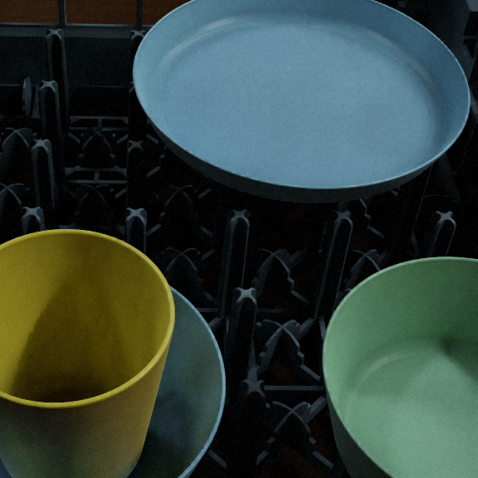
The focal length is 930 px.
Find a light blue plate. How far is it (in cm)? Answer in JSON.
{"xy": [377, 92], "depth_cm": 53.6}
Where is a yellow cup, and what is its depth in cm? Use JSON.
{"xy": [57, 378], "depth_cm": 38.5}
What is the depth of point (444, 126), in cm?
51.1
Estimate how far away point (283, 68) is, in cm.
55.0
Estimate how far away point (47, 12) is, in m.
0.759
